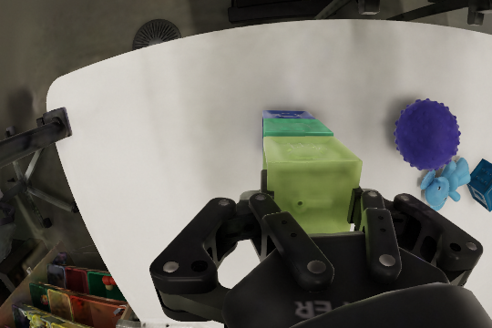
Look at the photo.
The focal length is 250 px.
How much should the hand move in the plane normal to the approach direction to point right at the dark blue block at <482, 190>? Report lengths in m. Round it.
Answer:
To center the dark blue block at <482, 190> on the tool axis, the gripper moves 0.32 metres right and 0.06 metres down.
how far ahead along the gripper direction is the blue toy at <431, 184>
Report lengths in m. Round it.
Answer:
About 0.12 metres, forward only.
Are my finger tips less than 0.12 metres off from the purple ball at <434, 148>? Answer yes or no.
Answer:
No.
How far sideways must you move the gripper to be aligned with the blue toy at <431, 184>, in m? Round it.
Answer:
Roughly 0.22 metres right for the blue toy at <431, 184>.
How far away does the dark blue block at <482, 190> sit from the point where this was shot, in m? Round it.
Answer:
0.25 metres.
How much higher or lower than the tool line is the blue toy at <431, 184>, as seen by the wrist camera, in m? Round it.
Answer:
A correction of 0.06 metres down.
